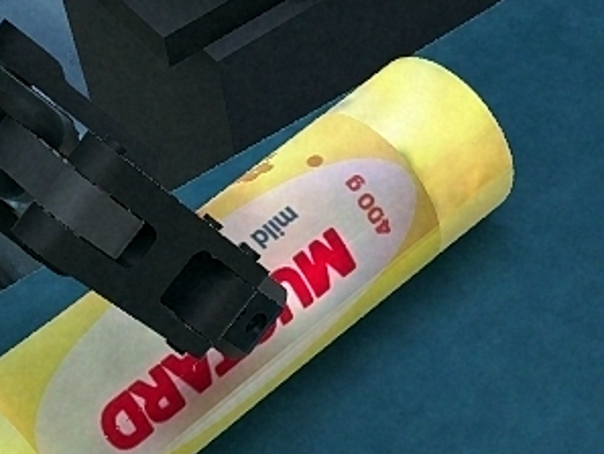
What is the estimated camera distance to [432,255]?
48.3 cm

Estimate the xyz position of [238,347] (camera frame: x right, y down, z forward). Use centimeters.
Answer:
(-1.5, 2.8, 36.5)

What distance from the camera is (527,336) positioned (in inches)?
19.15

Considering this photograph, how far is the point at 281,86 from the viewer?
0.619 metres

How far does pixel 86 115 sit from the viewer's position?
329mm

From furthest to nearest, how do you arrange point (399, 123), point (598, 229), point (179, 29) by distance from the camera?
point (179, 29) → point (598, 229) → point (399, 123)

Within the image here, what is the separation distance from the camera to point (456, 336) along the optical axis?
48.9 cm

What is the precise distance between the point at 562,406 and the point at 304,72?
8.14 inches

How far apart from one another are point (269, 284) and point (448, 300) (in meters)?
0.138

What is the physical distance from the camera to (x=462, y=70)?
567 mm

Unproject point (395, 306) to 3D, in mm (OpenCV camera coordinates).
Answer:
(30, 25, 499)

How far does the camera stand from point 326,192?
1.502 ft

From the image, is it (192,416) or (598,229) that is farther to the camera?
(598,229)

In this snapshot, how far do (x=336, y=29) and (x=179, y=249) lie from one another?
325mm

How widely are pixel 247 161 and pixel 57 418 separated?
0.526 feet

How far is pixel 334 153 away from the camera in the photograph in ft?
1.528

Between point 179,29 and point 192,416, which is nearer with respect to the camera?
point 192,416

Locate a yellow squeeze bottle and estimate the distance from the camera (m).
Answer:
(135, 422), 0.422 m
